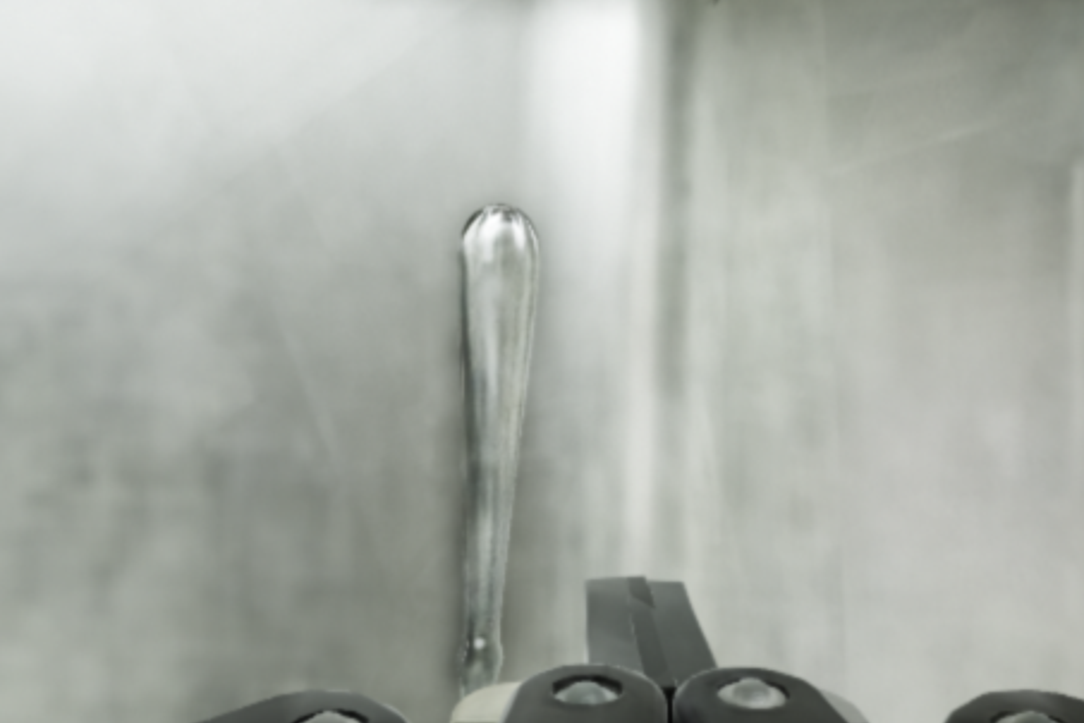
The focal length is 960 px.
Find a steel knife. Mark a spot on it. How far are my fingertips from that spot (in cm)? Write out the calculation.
Where the fingertips would meet: at (635, 666), depth ≈ 11.4 cm
Steel knife: at (491, 254), depth ≈ 23.9 cm
Ahead = object depth - fingertip depth = 23.9 - 11.4 = 12.5 cm
Right of the fingertips ≈ -2.8 cm
Down from the fingertips ≈ -4.6 cm
Distance = √(ahead² + right² + down²) = √(12.5² + (-2.8)² + (-4.6)²) = 13.6 cm
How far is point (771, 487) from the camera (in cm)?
21.5
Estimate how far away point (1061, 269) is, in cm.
16.1
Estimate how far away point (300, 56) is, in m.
0.222
